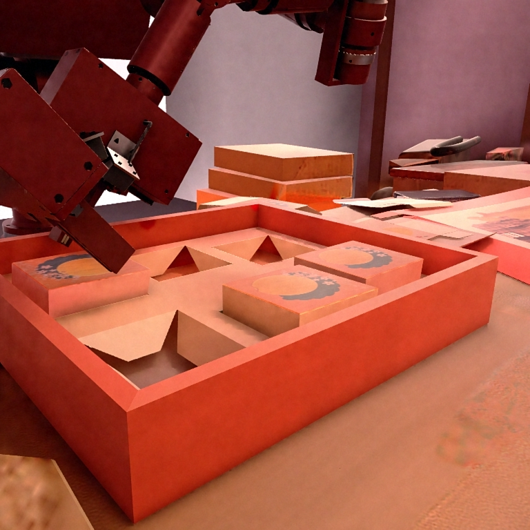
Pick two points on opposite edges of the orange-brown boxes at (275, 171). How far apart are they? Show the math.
Actual size ≈ 52.5 cm
Opposite edges: (213, 163), (352, 181)
Apparent size = √((352 - 213)² + (181 - 163)²) = 140 px
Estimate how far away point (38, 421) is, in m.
0.329
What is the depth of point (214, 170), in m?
1.921
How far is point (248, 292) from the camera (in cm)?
39.0
